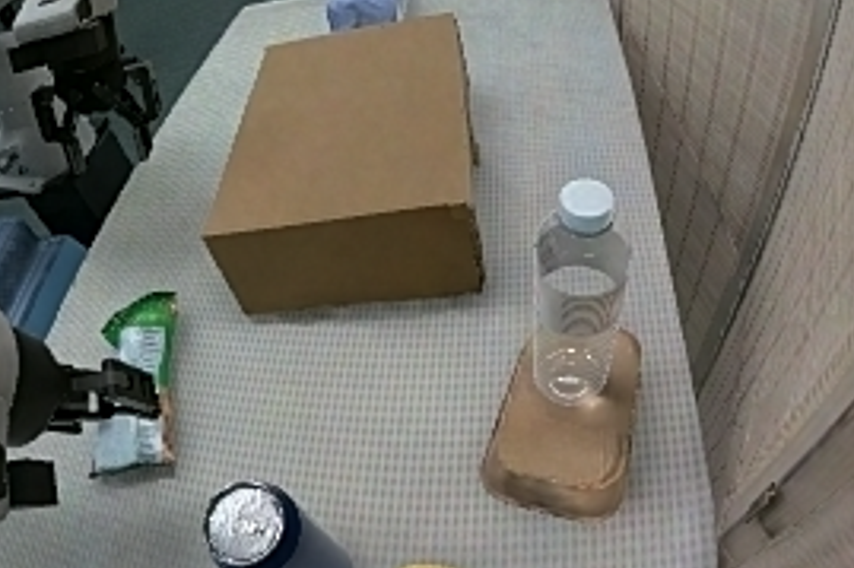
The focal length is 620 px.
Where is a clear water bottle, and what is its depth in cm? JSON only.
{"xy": [588, 303], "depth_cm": 35.1}
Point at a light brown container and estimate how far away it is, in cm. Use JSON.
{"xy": [579, 458], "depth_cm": 44.6}
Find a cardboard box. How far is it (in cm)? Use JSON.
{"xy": [303, 191], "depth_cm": 55.7}
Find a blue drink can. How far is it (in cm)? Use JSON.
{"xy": [236, 531], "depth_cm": 34.0}
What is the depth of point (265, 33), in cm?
103.6
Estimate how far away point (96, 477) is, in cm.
54.3
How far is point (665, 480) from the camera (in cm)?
47.1
